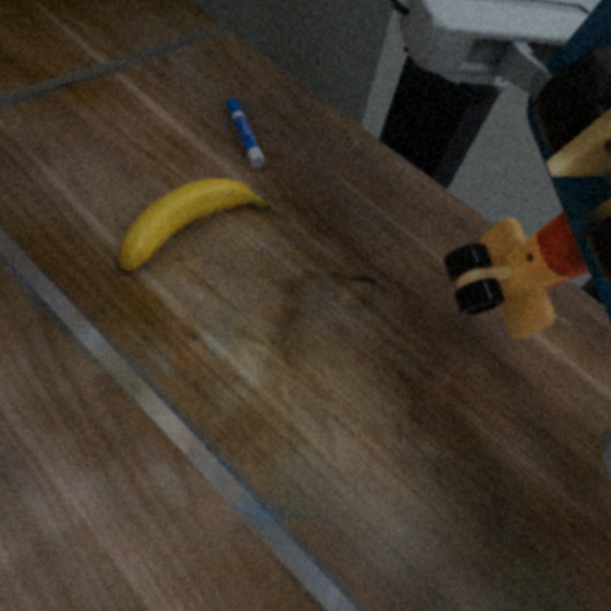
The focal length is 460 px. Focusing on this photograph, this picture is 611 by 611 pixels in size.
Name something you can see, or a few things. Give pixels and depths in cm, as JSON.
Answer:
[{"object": "banana", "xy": [155, 236], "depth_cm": 47.9}]

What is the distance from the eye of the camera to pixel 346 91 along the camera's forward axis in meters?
1.57

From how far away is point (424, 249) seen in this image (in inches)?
22.26

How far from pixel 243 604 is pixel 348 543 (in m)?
0.09

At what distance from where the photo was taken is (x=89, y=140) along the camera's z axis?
0.58 m

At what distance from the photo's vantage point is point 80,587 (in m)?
0.32

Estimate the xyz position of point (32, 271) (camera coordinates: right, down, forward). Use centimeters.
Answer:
(-27.3, -2.8, 46.3)

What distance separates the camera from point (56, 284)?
0.46 meters

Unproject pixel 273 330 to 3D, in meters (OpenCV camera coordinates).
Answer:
(-0.033, 0.032, 0.468)

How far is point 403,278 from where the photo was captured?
0.53 meters

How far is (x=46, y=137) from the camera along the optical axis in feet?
1.88

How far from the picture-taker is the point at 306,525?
14.48 inches
